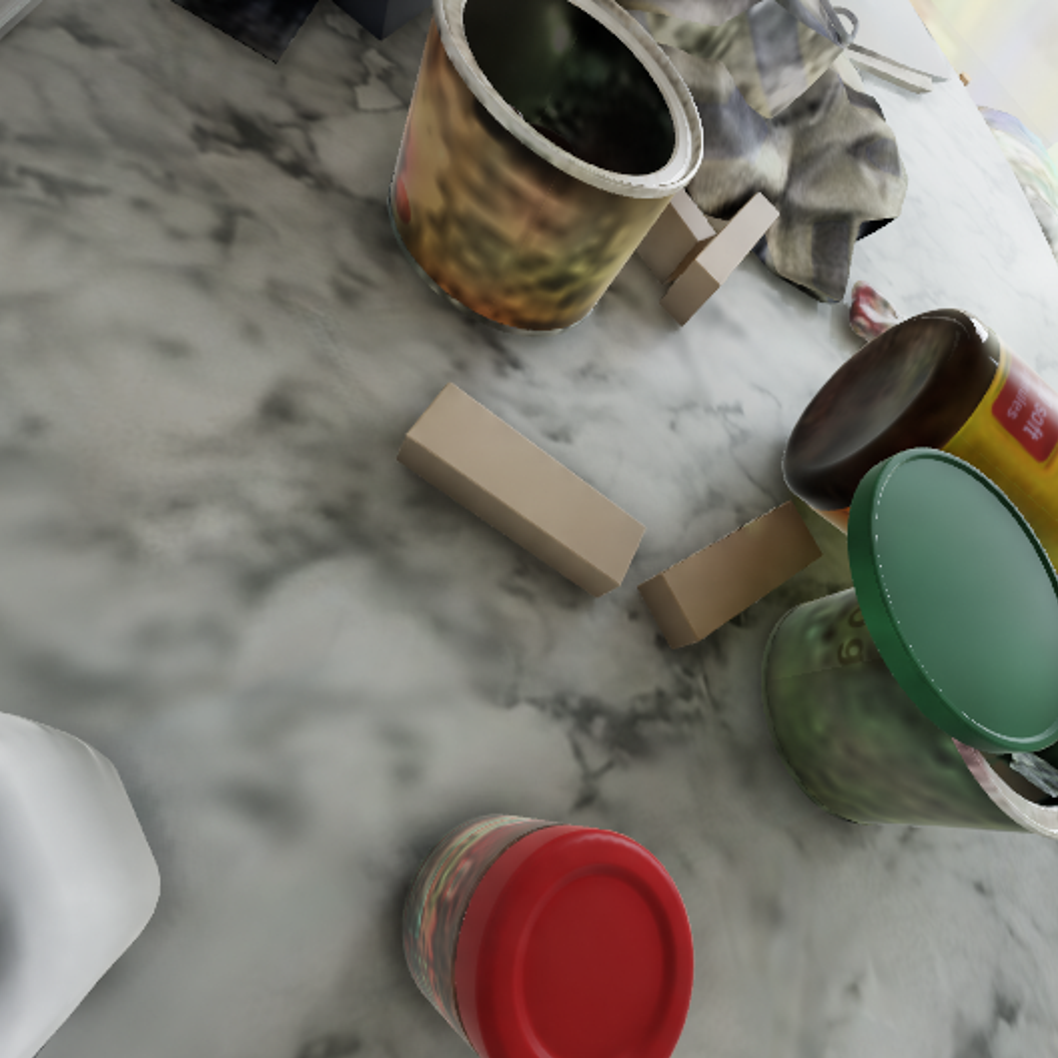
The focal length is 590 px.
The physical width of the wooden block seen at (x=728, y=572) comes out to 2.4 cm.
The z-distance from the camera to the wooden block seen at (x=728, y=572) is 19.9 cm.
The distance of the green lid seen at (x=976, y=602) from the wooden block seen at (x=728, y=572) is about 6.9 cm.
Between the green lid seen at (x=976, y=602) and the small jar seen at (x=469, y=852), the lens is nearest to the small jar.
